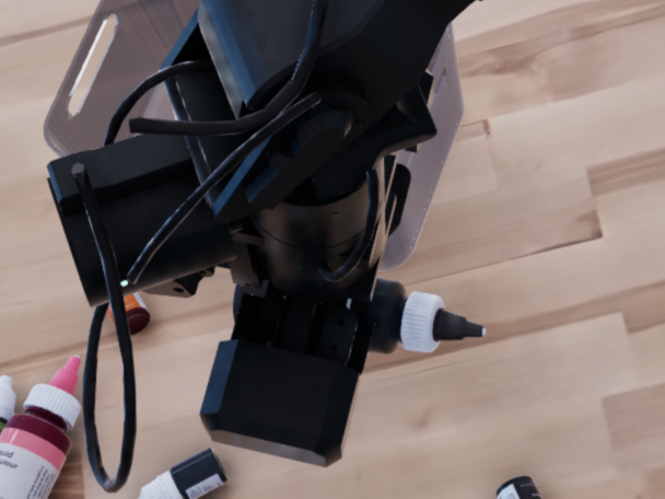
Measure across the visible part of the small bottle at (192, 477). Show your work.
True span ~ 2.5 cm
Edge pixels: (176, 486), (220, 462)
Span in the image = sqrt((220 - 176)**2 + (486 - 462)**2) = 50 px
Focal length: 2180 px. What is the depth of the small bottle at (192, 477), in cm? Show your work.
Distance = focal length * true span / span in the image = 2180 * 2.5 / 50 = 109.0 cm
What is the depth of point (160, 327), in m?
1.147
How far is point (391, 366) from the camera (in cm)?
110.2
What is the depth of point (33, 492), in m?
1.087
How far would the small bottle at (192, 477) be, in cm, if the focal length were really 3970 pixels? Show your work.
Distance = focal length * true span / span in the image = 3970 * 2.5 / 50 = 198.5 cm
